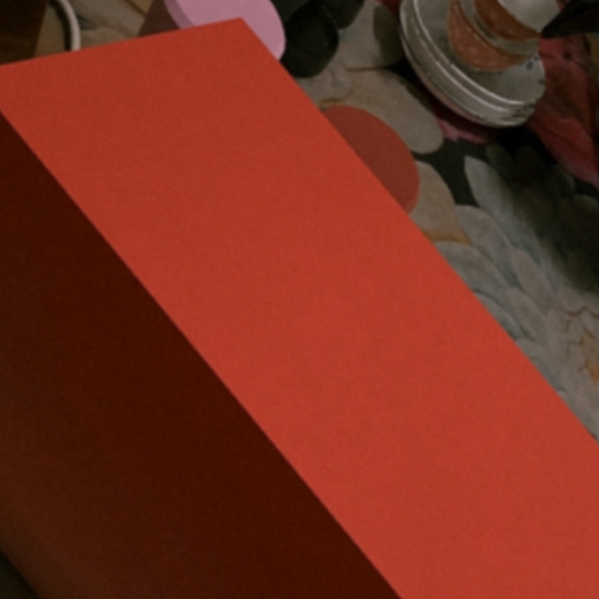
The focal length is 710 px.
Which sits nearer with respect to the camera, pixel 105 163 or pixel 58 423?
pixel 105 163

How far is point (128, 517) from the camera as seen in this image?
0.249m

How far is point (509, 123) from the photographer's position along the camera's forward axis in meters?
0.804

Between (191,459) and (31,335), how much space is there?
6.9cm

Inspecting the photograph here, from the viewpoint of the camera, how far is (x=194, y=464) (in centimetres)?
20.1

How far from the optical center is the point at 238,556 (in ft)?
0.692

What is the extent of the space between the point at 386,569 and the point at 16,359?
0.477ft

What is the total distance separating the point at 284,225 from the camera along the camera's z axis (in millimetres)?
208

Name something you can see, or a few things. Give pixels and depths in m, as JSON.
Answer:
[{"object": "white cottage plate", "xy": [435, 71], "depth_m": 0.749}, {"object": "white leaf pattern plate", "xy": [512, 123], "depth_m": 0.803}, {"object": "red box", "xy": [96, 301], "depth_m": 0.193}]

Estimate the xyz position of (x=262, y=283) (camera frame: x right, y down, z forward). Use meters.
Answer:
(-0.010, -0.004, 0.194)

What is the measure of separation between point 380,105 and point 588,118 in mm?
385

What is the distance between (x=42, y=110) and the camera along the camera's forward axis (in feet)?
0.607

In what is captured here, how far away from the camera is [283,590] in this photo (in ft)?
0.668

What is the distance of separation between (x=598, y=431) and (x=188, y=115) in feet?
1.938

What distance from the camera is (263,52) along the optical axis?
0.789ft

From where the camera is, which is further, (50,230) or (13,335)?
(13,335)

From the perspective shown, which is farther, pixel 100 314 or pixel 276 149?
pixel 276 149

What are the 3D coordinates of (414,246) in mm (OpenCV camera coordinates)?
(37, -17, 232)
